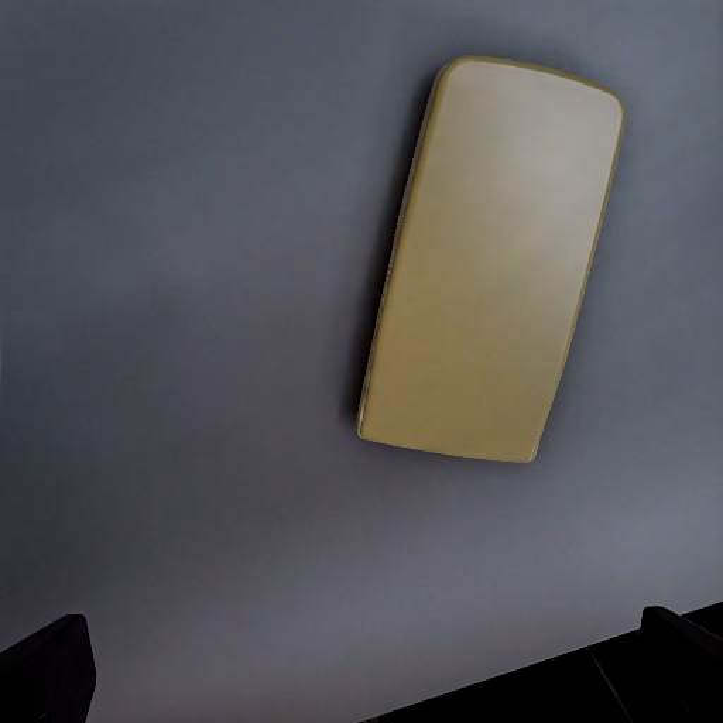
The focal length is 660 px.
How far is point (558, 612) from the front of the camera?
32.8cm

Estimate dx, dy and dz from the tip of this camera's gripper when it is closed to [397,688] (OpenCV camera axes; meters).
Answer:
(0.018, 0.120, 0.226)

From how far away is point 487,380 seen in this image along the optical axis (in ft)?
0.88

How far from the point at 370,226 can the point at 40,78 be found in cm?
13.1

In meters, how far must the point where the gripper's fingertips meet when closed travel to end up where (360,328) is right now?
0.18

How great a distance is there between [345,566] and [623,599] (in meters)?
0.14

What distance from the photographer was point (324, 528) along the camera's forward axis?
0.992 ft

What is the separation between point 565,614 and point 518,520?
6.2cm

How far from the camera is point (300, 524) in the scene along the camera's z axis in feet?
0.99

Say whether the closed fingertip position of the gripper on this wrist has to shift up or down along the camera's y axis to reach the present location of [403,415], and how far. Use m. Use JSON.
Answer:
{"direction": "up", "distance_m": 0.023}

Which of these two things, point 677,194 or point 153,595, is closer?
point 677,194

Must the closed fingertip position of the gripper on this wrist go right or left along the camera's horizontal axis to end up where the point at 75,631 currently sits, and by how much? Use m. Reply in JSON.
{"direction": "left", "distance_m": 0.045}

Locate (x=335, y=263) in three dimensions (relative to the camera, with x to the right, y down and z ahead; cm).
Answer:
(-1.1, -4.0, 26.7)

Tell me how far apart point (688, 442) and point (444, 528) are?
0.394 ft

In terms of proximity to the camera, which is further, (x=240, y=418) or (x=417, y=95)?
(x=240, y=418)

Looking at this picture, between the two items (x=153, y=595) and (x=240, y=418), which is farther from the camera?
(x=153, y=595)

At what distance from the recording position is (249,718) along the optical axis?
0.33 metres

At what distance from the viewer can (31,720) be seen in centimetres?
8.8

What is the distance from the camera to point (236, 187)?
0.25m

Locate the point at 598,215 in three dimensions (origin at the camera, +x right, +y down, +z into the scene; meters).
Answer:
(0.090, -0.056, 0.252)

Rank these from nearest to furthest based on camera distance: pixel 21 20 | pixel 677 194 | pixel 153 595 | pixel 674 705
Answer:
pixel 674 705 → pixel 21 20 → pixel 677 194 → pixel 153 595

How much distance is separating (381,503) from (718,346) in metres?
0.17

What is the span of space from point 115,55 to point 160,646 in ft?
0.84

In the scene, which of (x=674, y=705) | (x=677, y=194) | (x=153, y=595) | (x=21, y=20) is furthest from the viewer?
(x=153, y=595)

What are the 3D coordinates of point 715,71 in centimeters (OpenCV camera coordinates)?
(13.8, -11.3, 25.7)

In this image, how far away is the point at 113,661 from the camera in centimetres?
31.4

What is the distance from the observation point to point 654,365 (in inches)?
11.50
